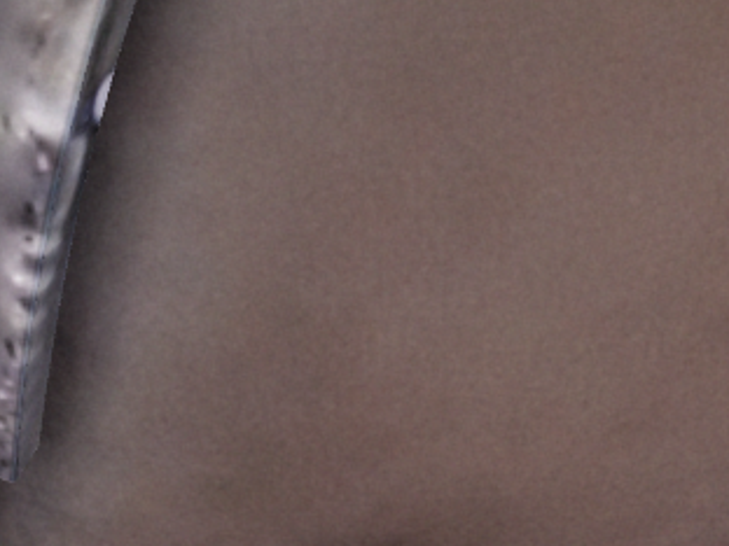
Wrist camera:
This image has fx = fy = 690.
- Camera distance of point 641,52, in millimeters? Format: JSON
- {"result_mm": 79}
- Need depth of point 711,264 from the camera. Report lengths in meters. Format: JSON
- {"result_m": 0.089}
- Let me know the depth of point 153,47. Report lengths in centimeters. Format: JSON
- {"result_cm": 8.1}
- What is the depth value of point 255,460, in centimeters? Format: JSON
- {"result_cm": 10.4}
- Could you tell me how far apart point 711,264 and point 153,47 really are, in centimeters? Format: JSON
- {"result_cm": 7.9}
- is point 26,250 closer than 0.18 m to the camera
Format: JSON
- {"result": true}
